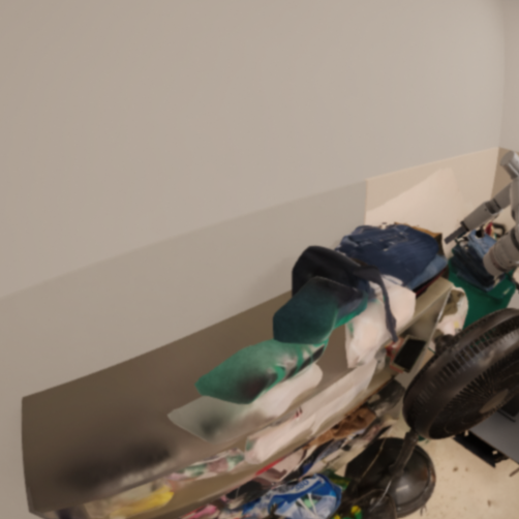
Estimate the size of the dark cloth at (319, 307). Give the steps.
Real span ≈ 18.1 cm
Endpoints: (277, 341), (348, 286)
Span in pixels = sqrt((348 - 277)^2 + (341 - 286)^2) = 90 px
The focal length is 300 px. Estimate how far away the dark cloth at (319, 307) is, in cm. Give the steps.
Depth = focal length * real span / span in pixels = 300 * 18.1 / 90 = 60.3 cm
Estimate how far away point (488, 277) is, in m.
1.336
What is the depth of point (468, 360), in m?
0.541
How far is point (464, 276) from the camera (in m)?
1.449
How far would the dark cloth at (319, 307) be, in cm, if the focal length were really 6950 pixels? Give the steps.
Depth = focal length * real span / span in pixels = 6950 * 18.1 / 90 = 1397.7 cm
